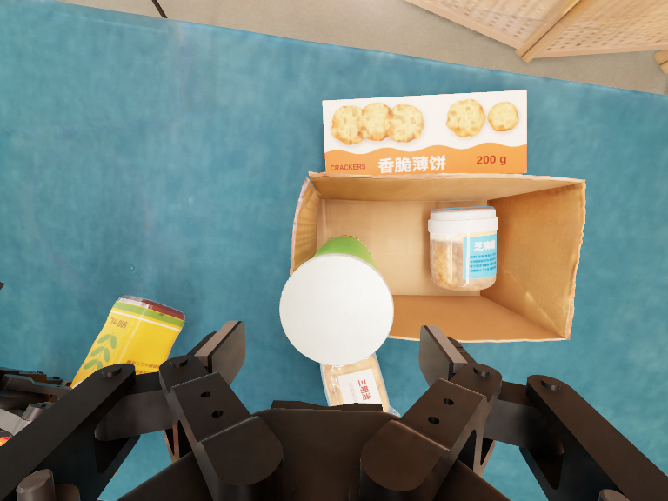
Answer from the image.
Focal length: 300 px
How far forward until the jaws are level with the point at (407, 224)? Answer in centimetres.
roughly 24.6 cm
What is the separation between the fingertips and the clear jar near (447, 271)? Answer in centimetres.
roughly 22.0 cm
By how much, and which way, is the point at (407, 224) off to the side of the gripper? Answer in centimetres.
9.2 cm right
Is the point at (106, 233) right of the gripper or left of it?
left
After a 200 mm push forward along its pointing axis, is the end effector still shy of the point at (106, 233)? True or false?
true
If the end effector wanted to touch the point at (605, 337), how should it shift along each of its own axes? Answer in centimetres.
36.0 cm right / 10.8 cm down / 23.9 cm forward
